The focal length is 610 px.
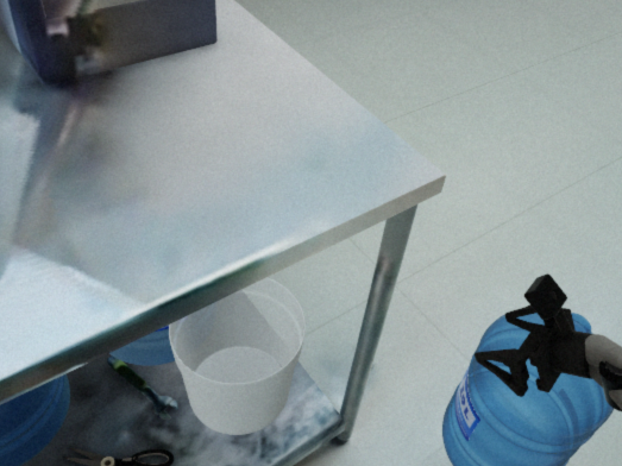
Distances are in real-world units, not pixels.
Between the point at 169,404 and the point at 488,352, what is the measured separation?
734 mm

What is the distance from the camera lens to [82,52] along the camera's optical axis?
825 mm

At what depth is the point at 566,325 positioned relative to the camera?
2.449ft

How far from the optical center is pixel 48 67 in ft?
2.660

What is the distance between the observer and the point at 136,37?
855 mm

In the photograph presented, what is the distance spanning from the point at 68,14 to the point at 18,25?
0.242 ft

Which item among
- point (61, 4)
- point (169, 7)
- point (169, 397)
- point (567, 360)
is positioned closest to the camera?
point (567, 360)

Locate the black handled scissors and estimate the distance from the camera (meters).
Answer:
(105, 465), 1.173 meters

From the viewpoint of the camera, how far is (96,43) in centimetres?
82.8

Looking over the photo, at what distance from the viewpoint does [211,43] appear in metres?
0.933

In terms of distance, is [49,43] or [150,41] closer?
[49,43]

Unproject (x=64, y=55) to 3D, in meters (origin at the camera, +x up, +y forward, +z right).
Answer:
(0.233, 0.813, -0.321)

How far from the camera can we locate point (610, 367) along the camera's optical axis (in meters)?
0.684

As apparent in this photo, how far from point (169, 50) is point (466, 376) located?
83.3 cm

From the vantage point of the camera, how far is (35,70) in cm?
83.2

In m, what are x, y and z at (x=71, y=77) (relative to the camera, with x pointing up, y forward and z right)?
(0.210, 0.839, -0.322)

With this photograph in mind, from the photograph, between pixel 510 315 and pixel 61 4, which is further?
pixel 510 315

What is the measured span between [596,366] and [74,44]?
2.573 feet
